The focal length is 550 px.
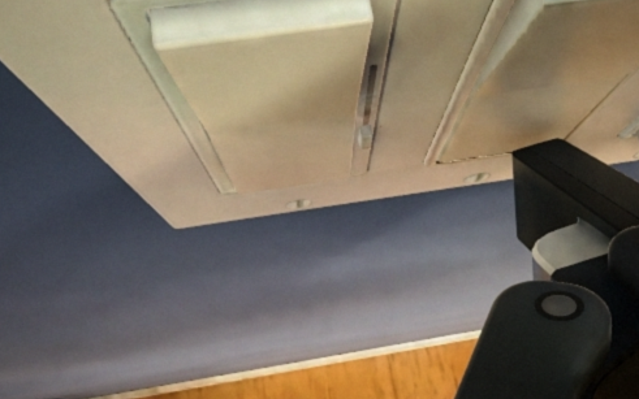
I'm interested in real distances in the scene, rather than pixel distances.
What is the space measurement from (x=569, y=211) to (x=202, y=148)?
0.216ft

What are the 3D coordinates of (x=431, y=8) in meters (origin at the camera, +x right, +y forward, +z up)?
(0.014, 0.071, 0.024)

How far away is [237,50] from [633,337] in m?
0.060

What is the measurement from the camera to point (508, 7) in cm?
7.2

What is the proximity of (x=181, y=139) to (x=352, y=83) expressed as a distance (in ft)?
0.109

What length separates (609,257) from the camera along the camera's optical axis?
0.076m

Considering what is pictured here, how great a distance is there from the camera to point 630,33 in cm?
7.6

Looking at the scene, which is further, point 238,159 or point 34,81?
point 238,159

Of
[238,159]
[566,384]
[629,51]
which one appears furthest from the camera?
[238,159]

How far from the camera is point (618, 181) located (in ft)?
0.308

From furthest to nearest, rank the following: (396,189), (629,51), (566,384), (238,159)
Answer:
(396,189) → (238,159) → (629,51) → (566,384)

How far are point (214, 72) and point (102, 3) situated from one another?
0.047ft

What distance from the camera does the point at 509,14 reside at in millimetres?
74

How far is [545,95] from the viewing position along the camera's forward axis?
0.098 meters

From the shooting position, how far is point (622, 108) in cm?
11.2

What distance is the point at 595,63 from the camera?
86 millimetres

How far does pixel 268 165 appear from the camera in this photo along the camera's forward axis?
0.109m

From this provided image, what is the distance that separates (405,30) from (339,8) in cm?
1.5

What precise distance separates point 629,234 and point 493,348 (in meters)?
0.030

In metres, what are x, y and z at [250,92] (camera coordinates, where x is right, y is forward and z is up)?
(-0.010, 0.078, 0.015)

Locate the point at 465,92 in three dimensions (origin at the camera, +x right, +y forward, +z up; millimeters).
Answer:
(25, 93, 18)

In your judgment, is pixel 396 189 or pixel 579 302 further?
pixel 396 189
